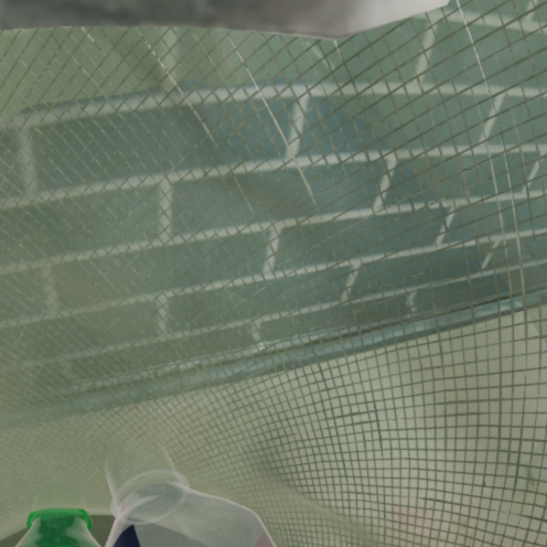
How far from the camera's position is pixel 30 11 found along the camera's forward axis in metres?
0.02

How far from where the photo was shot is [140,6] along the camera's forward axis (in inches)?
0.95

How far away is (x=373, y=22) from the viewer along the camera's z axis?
2.8cm

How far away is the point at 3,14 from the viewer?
0.02 m

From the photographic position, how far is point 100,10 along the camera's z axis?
0.079 feet

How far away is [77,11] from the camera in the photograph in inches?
0.94

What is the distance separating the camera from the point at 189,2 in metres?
0.02
